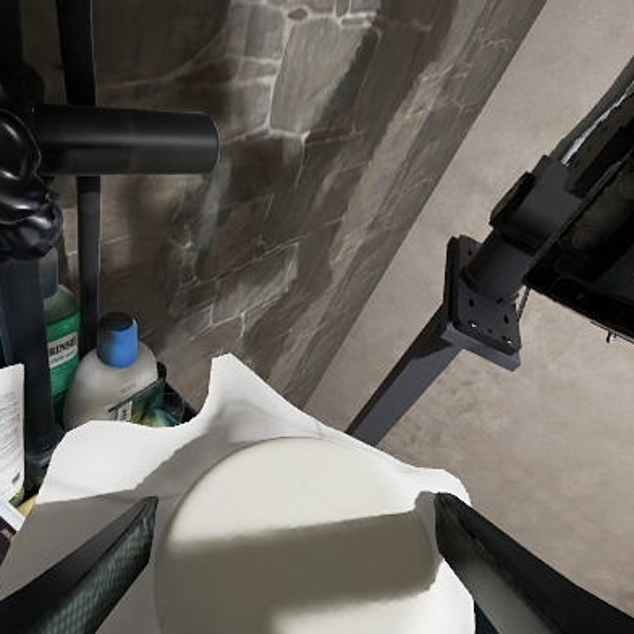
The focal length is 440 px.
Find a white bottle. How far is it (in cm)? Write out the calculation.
Position in the image: (102, 384)
Endpoints: (79, 362), (119, 402)
Span in pixels = sqrt((119 - 79)^2 + (402 - 362)^2) = 57 px
True span ≈ 5.4 cm
Distance from the camera = focal length * true span / span in pixels = 440 * 5.4 / 57 = 41.7 cm
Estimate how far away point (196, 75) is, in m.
0.351
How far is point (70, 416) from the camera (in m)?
0.419
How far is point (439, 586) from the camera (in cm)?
8.1
